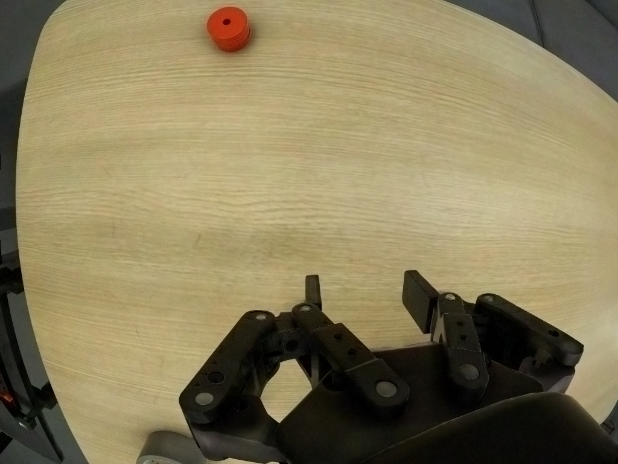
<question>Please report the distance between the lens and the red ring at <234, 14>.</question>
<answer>201 mm from the camera.</answer>
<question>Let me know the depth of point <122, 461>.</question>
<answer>It's about 297 mm away.</answer>
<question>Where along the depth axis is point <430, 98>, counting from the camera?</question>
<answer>The camera is 259 mm from point <430, 98>.</answer>
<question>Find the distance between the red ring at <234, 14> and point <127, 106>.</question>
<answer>It's about 136 mm.</answer>
